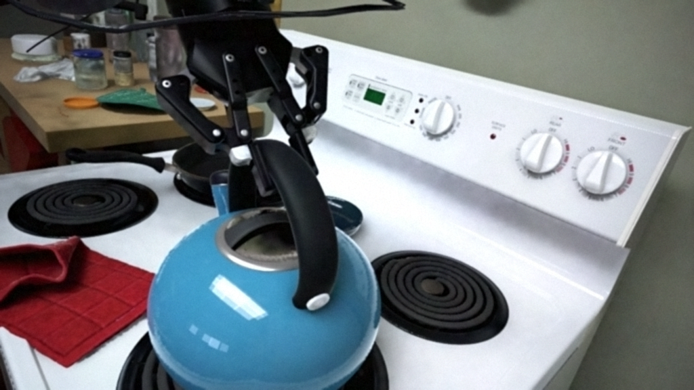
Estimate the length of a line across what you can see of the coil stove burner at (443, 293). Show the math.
Actual size: about 14.1 cm
Edge pixels: (380, 278), (492, 306)
Size in the image = sqrt((492 - 380)^2 + (306 - 278)^2) = 115 px
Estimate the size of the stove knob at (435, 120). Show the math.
Actual size: about 5.0 cm
Edge pixels: (430, 132), (445, 102)
Size in the image = sqrt((445 - 430)^2 + (132 - 102)^2) = 34 px
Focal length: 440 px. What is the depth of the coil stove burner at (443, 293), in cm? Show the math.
Distance = focal length * actual size / size in the image = 440 * 14.1 / 115 = 53.9 cm
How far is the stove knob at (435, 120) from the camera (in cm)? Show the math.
Distance = focal length * actual size / size in the image = 440 * 5.0 / 34 = 64.7 cm
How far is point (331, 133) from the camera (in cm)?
90.4
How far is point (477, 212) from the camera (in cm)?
69.5
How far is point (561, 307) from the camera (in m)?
0.569
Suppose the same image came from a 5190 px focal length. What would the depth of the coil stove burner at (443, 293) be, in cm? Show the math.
Distance = focal length * actual size / size in the image = 5190 * 14.1 / 115 = 636.3 cm
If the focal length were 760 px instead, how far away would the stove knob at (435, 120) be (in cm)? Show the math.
Distance = focal length * actual size / size in the image = 760 * 5.0 / 34 = 111.8 cm
